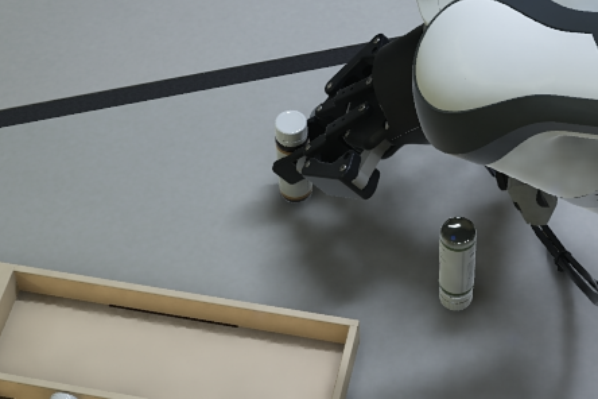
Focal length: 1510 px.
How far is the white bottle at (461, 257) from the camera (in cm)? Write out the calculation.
True size ≈ 2.4 cm
Opposite edges: (439, 257), (475, 257)
Size in pixels = 475 − 439 = 36 px
Distance = focal length × true size ÷ size in pixels = 1510 × 2.4 ÷ 36 = 100.7 cm
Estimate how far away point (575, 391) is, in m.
1.001
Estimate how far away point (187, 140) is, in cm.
115.4
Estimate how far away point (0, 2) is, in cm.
126.0
